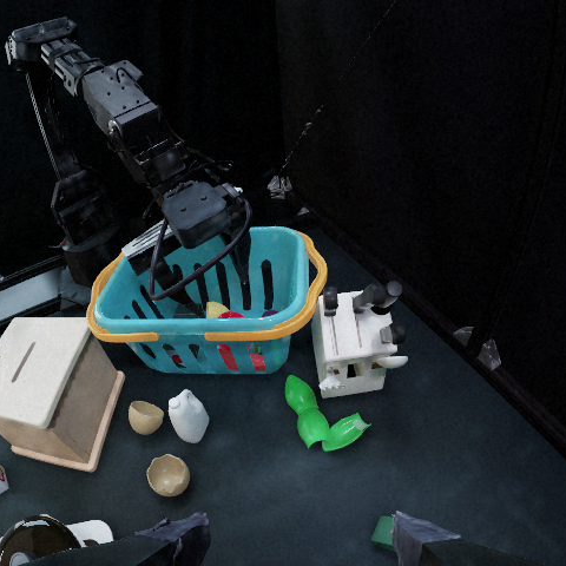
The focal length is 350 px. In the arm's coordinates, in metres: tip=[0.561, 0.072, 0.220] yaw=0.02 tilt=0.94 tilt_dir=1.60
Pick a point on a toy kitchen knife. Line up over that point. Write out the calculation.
Toy kitchen knife: pixel (368, 300)
Where the gripper would land: below the picture
Error right in the picture ≈ 0.048 m
Error up in the picture ≈ 0.191 m
Picture right, in the arm's axes = (cos(yaw), sin(yaw)) = (cos(0.02), sin(0.02)) = (1.000, 0.020)
Picture up, in the arm's axes = (-sin(yaw), cos(yaw)) = (-0.020, 1.000)
Move = error right × picture right + error up × picture up = 0.048 × (1.000, 0.020) + 0.191 × (-0.020, 1.000) = (0.044, 0.192) m
Goal = tip + move = (0.561, 0.072) + (0.044, 0.192) = (0.605, 0.264) m
Distance to move = √(0.044² + 0.192²) = 0.197 m
Lined up before the move (within 0.02 m)? 0.197 ≥ 0.02, so no
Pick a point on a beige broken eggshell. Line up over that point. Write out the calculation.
Beige broken eggshell: pixel (140, 416)
Where the gripper would land: below the picture
Error right in the picture ≈ -0.190 m
Error up in the picture ≈ 0.140 m
Picture right, in the arm's axes = (cos(yaw), sin(yaw)) = (cos(0.02), sin(0.02)) = (1.000, 0.020)
Picture up, in the arm's axes = (-sin(yaw), cos(yaw)) = (-0.020, 1.000)
Move = error right × picture right + error up × picture up = -0.190 × (1.000, 0.020) + 0.140 × (-0.020, 1.000) = (-0.193, 0.136) m
Goal = tip + move = (0.561, 0.072) + (-0.193, 0.136) = (0.368, 0.208) m
Distance to move = √((-0.193)² + 0.136²) = 0.236 m
Lined up before the move (within 0.02 m)? 0.236 ≥ 0.02, so no
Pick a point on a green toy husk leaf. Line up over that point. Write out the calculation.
Green toy husk leaf: pixel (301, 395)
Where the gripper would land: below the picture
Error right in the picture ≈ -0.017 m
Error up in the picture ≈ 0.195 m
Picture right, in the arm's axes = (cos(yaw), sin(yaw)) = (cos(0.02), sin(0.02)) = (1.000, 0.020)
Picture up, in the arm's axes = (-sin(yaw), cos(yaw)) = (-0.020, 1.000)
Move = error right × picture right + error up × picture up = -0.017 × (1.000, 0.020) + 0.195 × (-0.020, 1.000) = (-0.021, 0.195) m
Goal = tip + move = (0.561, 0.072) + (-0.021, 0.195) = (0.540, 0.267) m
Distance to move = √((-0.021)² + 0.195²) = 0.196 m
Lined up before the move (within 0.02 m)? 0.196 ≥ 0.02, so no
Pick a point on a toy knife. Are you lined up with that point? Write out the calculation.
Toy knife: pixel (330, 300)
Where the gripper would land: below the picture
Error right in the picture ≈ 0.016 m
Error up in the picture ≈ 0.180 m
Picture right, in the arm's axes = (cos(yaw), sin(yaw)) = (cos(0.02), sin(0.02)) = (1.000, 0.020)
Picture up, in the arm's axes = (-sin(yaw), cos(yaw)) = (-0.020, 1.000)
Move = error right × picture right + error up × picture up = 0.016 × (1.000, 0.020) + 0.180 × (-0.020, 1.000) = (0.012, 0.180) m
Goal = tip + move = (0.561, 0.072) + (0.012, 0.180) = (0.573, 0.252) m
Distance to move = √(0.012² + 0.180²) = 0.180 m
Lined up (within 0.02 m)? 0.180 ≥ 0.02, so no
